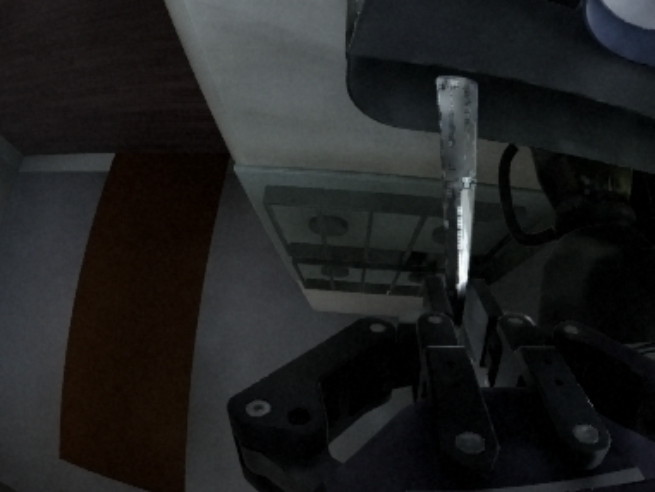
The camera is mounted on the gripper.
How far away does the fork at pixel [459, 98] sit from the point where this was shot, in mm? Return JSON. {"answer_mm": 159}
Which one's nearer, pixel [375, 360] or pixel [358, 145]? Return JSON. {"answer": "pixel [375, 360]"}
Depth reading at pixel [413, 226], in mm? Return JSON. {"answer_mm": 786}
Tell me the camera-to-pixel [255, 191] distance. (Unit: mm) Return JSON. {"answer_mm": 709}
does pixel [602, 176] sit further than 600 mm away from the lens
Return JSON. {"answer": false}
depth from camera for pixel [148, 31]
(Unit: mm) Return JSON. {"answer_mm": 1395}
